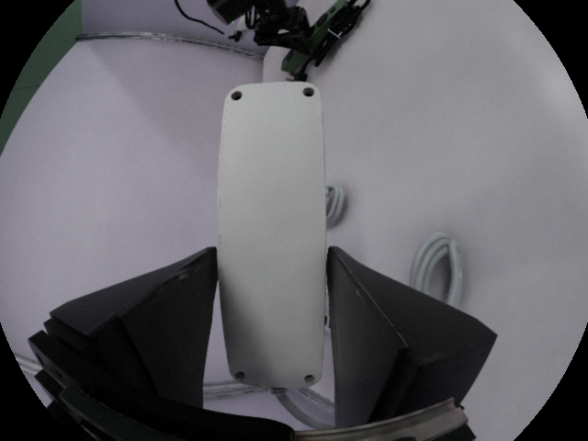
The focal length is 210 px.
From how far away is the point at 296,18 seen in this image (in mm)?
284

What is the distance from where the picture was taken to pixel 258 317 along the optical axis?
0.090 m

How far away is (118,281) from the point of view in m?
0.341

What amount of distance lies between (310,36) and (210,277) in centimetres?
47.4

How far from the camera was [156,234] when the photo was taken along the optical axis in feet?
1.370

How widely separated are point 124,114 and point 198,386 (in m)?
0.694

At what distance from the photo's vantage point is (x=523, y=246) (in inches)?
3.53

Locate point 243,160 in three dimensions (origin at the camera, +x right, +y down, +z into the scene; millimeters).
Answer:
(-22, -27, 92)

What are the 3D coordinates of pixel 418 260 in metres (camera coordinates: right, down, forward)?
(0.086, 0.028, 0.130)

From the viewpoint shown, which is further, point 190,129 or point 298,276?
point 190,129

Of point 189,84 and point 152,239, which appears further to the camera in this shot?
point 189,84

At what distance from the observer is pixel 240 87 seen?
0.303ft

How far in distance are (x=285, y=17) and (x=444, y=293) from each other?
490 millimetres

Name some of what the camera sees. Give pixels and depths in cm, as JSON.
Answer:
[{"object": "white power strip", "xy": [263, 335], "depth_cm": 9.0}]

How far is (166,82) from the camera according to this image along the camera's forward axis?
1.724 ft

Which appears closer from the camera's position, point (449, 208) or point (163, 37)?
point (449, 208)

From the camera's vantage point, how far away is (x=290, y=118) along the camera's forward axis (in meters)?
0.092

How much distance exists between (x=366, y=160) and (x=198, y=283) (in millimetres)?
231
